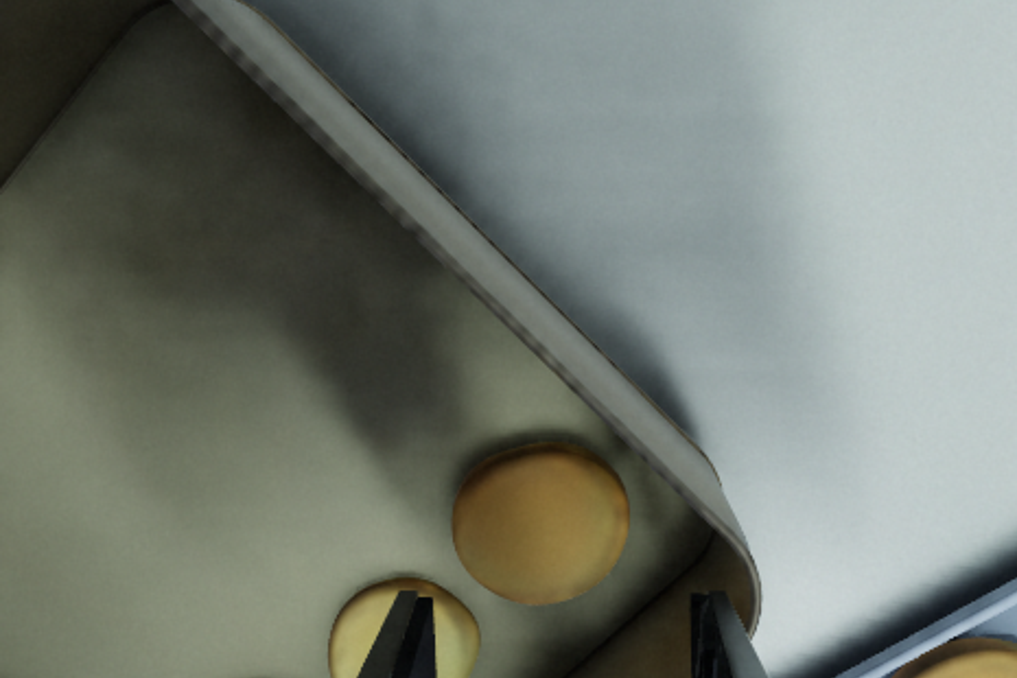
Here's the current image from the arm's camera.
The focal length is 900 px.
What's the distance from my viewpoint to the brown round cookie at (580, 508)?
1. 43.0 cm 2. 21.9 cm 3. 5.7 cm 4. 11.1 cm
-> 2
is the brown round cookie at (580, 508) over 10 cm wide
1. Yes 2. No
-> 2
